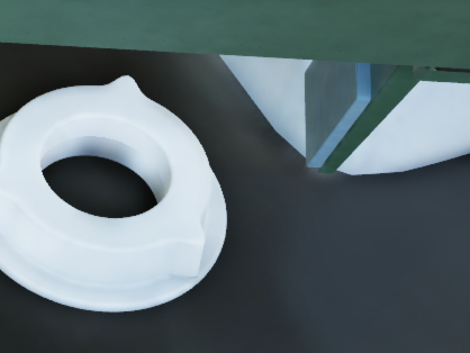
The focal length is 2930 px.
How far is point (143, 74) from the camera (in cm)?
75.6
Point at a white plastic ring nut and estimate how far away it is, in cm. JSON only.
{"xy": [147, 266], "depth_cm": 70.4}
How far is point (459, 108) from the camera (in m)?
0.742
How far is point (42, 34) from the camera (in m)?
0.546
